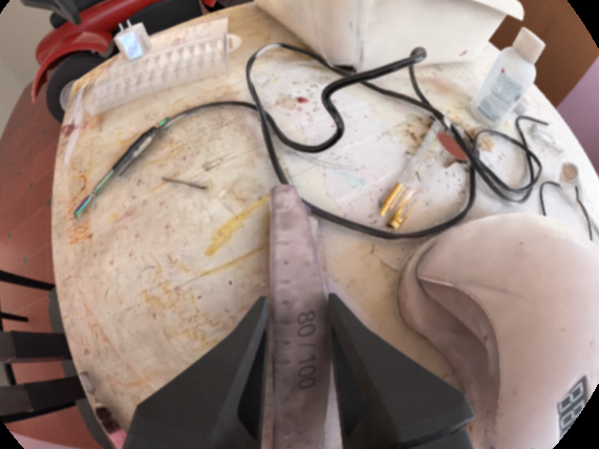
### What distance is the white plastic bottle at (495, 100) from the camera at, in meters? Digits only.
0.161

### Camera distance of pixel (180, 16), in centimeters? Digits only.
96.4

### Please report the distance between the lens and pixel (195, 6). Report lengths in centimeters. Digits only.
95.2

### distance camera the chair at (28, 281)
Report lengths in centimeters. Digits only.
49.4

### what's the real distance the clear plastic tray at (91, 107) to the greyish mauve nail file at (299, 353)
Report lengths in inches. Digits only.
11.9

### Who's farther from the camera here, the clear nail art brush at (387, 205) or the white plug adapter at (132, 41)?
white plug adapter

